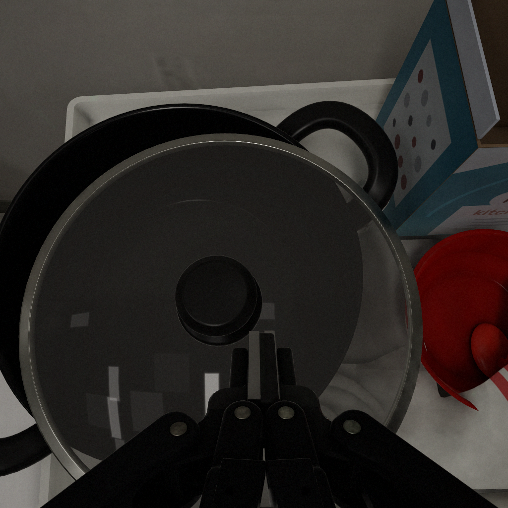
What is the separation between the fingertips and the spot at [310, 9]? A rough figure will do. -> Estimated at 44 cm.
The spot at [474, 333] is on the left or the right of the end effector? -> Right, as far as I can tell.
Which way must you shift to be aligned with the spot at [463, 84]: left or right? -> Right for the spot at [463, 84].
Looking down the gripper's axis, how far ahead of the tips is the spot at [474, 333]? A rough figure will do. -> Close to 17 cm.
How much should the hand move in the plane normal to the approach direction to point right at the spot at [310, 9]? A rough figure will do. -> It's 6 cm to the right and 17 cm up.
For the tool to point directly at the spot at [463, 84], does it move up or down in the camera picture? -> In the picture, up.
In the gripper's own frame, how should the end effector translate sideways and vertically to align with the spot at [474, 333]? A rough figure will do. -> In the end effector's frame, pointing the fingers straight at the spot at [474, 333] calls for a shift of 20 cm to the right and 11 cm down.
